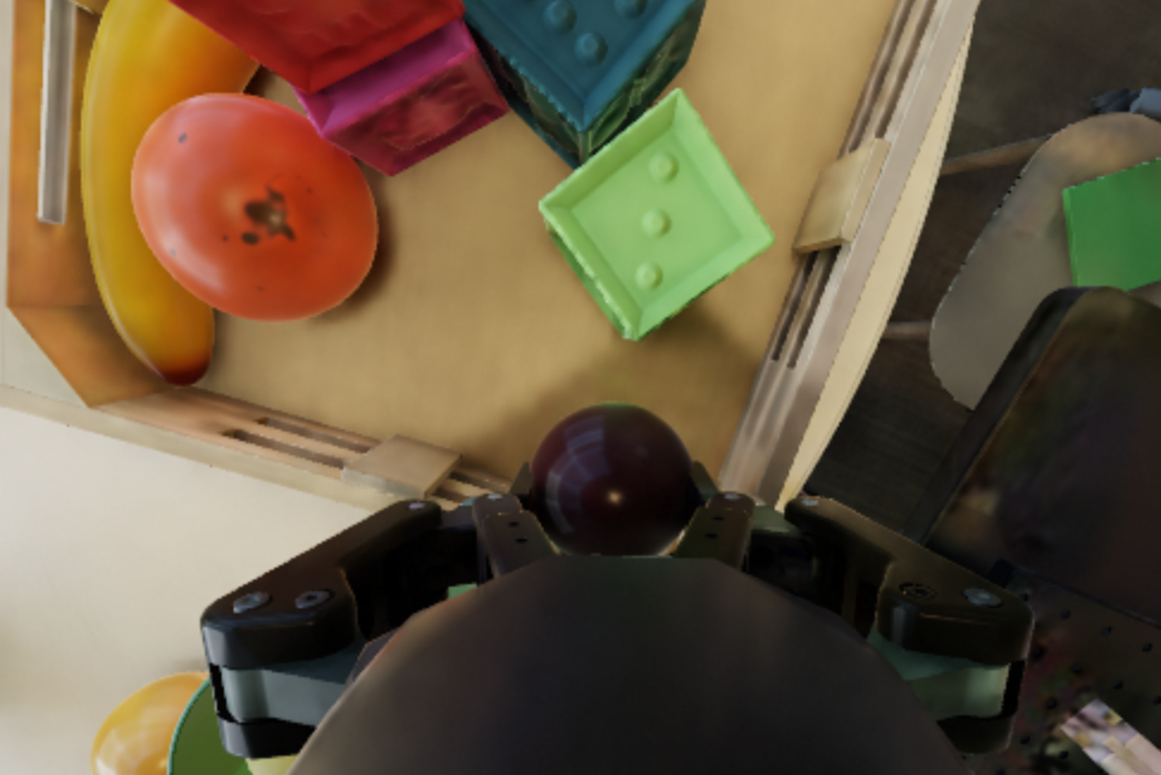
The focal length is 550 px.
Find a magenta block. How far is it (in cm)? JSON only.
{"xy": [411, 108], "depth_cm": 18.0}
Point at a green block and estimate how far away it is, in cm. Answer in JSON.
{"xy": [628, 246], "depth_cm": 17.5}
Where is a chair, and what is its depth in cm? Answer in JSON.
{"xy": [1031, 208], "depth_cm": 80.5}
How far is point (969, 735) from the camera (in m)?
0.093
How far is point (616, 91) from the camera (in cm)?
16.2
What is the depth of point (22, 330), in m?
0.186
